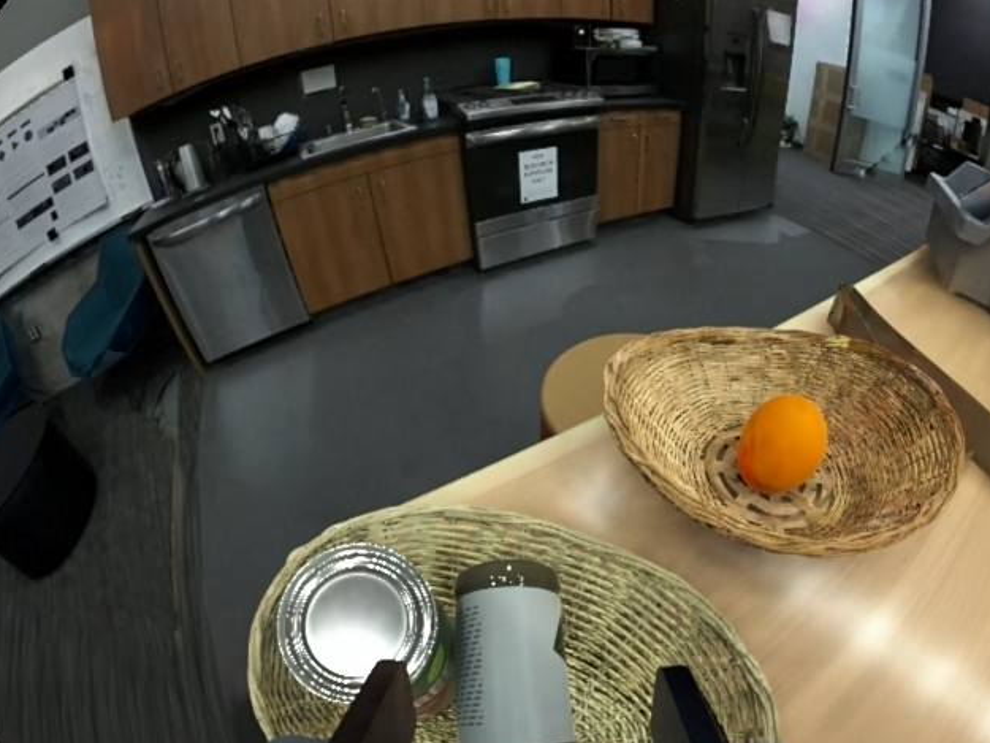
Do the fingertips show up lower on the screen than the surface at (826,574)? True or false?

True

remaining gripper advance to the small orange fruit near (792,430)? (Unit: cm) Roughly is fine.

15 centimeters

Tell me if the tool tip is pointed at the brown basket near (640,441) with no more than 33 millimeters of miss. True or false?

False

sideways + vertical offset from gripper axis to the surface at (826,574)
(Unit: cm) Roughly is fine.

17 centimeters right, 5 centimeters down

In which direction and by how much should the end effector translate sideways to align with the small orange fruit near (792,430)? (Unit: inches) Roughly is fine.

6 inches right

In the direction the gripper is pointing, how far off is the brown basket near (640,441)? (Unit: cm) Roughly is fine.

16 centimeters

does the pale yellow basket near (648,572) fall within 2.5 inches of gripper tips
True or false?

False

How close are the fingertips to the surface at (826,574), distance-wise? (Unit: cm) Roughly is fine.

22 centimeters

